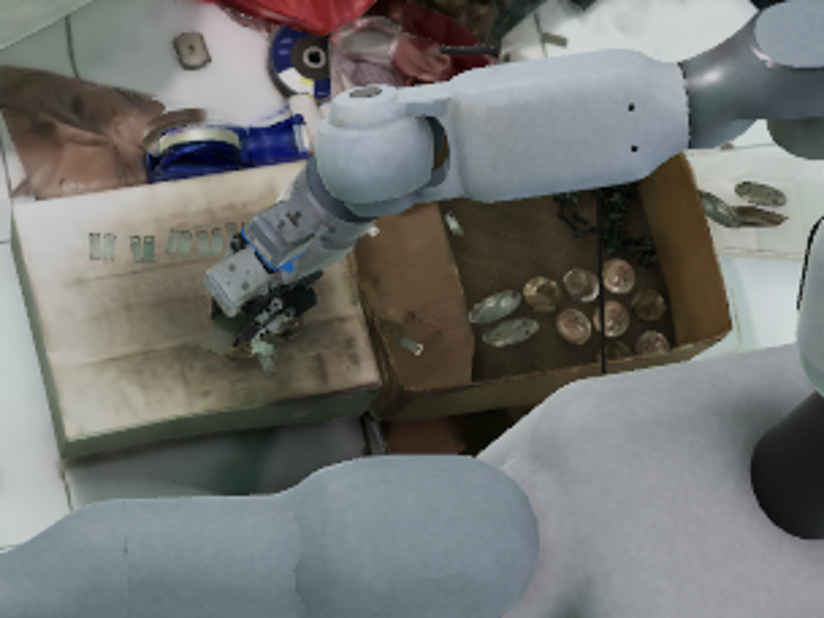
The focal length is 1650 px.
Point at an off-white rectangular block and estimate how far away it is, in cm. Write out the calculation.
Position in the image: (139, 361)
Edges: (175, 182), (214, 430)
Apparent size = sqrt((214 - 175)^2 + (430 - 182)^2) = 251 px
Actual size ≈ 25.7 cm
Depth = focal length * actual size / apparent size = 1650 * 25.7 / 251 = 168.9 cm
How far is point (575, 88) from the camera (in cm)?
126.9
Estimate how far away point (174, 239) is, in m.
1.67
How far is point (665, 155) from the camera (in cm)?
130.2
